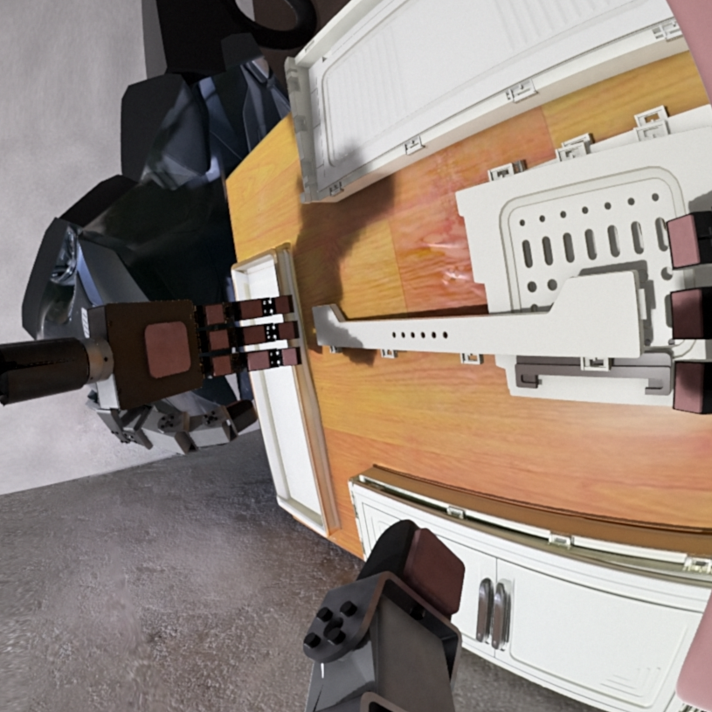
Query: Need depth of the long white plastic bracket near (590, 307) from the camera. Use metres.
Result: Close to 0.242 m.
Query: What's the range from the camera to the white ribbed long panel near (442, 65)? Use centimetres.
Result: That's 29.1 cm.
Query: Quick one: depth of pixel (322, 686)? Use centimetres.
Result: Pixel (322, 686) sits about 6.9 cm away.
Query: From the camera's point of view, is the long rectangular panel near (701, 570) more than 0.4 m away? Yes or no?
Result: no
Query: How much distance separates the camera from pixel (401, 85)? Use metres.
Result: Maybe 0.333 m.
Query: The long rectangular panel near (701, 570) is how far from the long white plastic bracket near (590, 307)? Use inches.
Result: 8.8 in or so.
